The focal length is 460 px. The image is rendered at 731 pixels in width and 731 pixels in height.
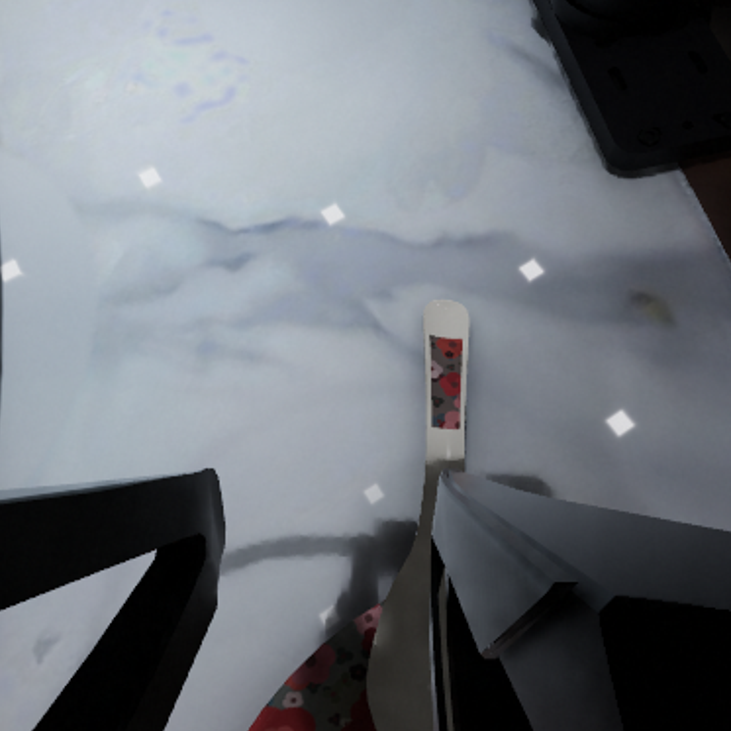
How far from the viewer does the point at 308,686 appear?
0.13 metres

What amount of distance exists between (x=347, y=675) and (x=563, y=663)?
14.5 cm

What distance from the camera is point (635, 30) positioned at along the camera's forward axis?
0.22 m

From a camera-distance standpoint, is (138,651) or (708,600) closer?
(708,600)

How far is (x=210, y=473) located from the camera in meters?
0.08

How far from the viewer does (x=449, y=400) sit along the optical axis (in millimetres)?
165

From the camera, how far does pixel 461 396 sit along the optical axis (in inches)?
6.50

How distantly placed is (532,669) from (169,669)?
5.6 centimetres

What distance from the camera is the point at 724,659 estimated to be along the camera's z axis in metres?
0.01

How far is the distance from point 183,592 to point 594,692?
2.66 inches

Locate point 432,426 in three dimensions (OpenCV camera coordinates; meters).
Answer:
(0.025, 0.022, 0.158)

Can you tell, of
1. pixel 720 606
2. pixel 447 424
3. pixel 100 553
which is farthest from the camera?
pixel 447 424

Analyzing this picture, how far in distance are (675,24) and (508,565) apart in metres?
0.31

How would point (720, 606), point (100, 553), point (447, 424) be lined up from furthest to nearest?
point (447, 424) → point (100, 553) → point (720, 606)

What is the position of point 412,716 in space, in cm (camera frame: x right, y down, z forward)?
(1.3, 9.6, 11.6)

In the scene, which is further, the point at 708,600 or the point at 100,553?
the point at 100,553

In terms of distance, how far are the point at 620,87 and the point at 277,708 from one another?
291mm

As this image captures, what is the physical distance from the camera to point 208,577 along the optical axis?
71 mm

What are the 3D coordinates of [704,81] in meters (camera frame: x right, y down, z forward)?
(0.161, -0.132, 0.209)

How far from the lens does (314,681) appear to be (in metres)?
0.13

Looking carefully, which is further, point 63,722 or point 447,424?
point 447,424

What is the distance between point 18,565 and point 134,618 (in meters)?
0.03

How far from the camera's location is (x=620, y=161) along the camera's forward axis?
20.5 cm
